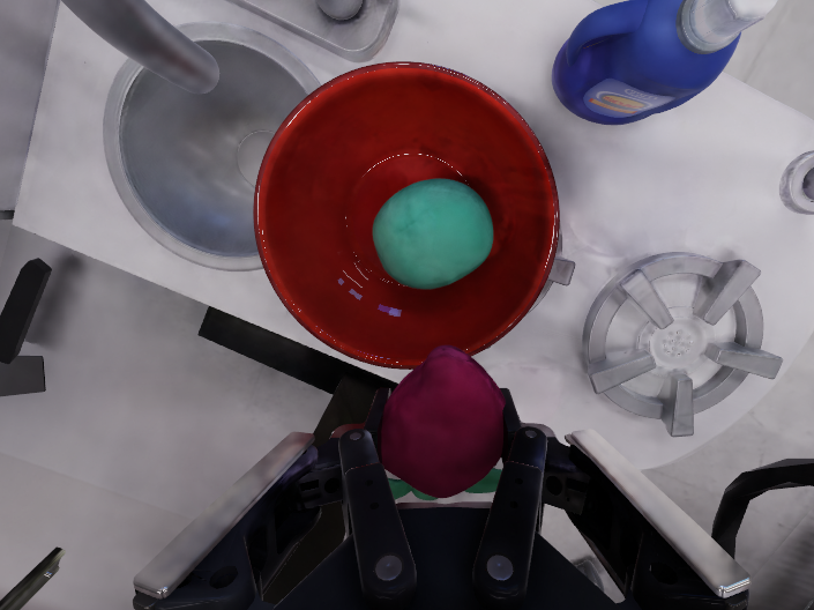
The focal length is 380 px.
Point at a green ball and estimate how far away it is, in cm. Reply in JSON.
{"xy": [428, 223], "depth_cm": 18.7}
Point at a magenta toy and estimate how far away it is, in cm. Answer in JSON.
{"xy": [462, 448], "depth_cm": 14.8}
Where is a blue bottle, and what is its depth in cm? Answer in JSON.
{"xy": [610, 67], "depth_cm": 18.6}
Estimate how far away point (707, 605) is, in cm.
8.2
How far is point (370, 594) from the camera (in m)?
0.080
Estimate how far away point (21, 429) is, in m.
0.791
